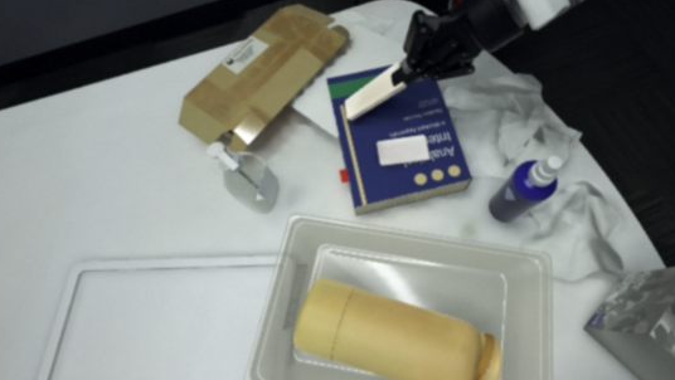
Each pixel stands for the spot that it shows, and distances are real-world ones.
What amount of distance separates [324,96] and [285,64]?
8.5 cm

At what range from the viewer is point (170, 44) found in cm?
173.3

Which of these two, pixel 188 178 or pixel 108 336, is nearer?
pixel 108 336

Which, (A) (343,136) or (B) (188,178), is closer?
(A) (343,136)

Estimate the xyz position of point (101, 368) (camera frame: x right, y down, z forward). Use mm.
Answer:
(-309, 240, 500)

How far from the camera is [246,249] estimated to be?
53.6 cm

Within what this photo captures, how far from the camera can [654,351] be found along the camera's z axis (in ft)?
1.00

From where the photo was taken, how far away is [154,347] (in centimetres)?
49.7

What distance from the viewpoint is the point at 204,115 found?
0.57 m

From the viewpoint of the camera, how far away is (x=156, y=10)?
1642 millimetres

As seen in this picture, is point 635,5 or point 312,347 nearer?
point 312,347

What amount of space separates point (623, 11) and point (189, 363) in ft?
7.09

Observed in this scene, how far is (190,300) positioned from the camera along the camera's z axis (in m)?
0.51

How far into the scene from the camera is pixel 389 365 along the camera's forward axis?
369 millimetres

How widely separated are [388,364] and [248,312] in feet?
0.72

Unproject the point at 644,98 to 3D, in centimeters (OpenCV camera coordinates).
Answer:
(134.3, -40.1, 123.8)

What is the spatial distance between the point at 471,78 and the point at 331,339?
49.9 cm
